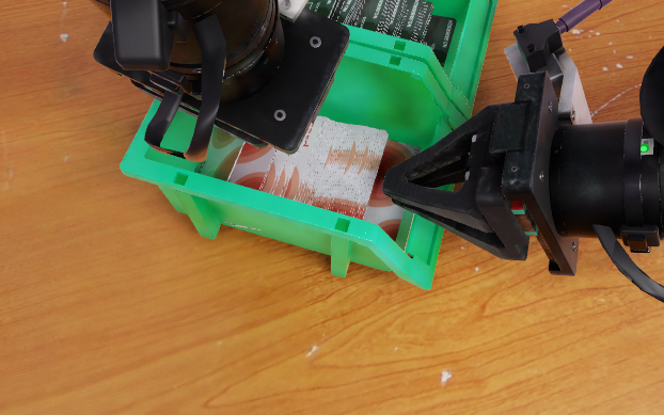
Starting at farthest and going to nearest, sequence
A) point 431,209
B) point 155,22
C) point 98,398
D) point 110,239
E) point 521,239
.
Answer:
point 110,239 > point 98,398 > point 431,209 > point 521,239 > point 155,22

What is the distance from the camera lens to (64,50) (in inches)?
16.80

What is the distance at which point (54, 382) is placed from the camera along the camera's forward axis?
331 millimetres

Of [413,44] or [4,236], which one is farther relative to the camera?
[4,236]

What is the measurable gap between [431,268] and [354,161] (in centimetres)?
8.9

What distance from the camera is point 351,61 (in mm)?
331

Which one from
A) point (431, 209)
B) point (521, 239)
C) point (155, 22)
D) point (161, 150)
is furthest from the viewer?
point (431, 209)

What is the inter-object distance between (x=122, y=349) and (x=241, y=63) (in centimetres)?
21.0

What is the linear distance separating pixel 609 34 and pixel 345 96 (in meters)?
0.238

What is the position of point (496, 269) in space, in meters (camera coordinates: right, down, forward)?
(0.109, 0.040, 0.358)

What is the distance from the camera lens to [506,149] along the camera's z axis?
240mm

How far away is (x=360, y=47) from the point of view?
13.00 inches

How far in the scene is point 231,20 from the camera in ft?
0.572

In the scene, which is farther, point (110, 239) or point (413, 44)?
point (110, 239)

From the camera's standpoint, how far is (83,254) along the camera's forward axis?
1.189 ft

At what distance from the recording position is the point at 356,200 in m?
0.354

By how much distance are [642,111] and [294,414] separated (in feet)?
0.793

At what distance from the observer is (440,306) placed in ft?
1.142

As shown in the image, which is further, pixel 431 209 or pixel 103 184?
pixel 103 184

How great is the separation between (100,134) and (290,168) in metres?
0.143

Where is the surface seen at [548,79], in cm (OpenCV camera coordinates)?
(10.1, -6.0, 25.2)

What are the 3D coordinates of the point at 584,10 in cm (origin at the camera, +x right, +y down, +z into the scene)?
(13.6, -10.6, 28.7)

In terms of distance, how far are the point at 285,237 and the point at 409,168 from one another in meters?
0.093
